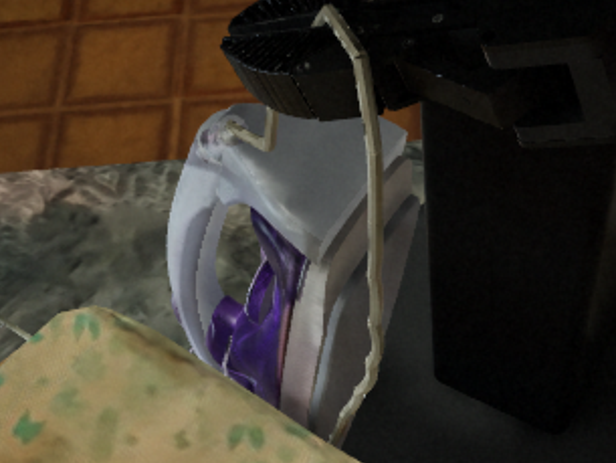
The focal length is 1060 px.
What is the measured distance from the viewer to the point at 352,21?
42.2 cm

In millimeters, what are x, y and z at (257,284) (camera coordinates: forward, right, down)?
(594, -28, 29)

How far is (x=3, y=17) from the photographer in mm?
1945

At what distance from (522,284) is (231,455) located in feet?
1.253

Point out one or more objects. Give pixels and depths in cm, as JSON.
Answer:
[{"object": "bent tube", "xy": [368, 100], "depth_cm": 39.1}, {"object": "ironing board", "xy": [192, 437], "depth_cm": 56.7}]

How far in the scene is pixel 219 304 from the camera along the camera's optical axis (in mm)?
648

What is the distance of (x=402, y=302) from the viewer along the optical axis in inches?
45.85

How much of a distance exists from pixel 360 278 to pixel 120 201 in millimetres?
1150

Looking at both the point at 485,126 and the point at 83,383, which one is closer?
the point at 83,383

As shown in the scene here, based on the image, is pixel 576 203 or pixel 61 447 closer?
pixel 61 447

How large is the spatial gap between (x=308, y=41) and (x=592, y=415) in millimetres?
756

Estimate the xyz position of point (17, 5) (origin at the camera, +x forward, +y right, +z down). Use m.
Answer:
(1.959, -0.532, -0.414)

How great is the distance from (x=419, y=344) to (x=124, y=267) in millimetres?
587

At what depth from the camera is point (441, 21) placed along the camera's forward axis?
39.1 centimetres

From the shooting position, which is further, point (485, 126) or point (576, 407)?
point (576, 407)

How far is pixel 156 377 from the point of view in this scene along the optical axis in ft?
1.935

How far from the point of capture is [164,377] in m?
0.589

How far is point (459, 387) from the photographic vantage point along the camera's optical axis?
42.83 inches
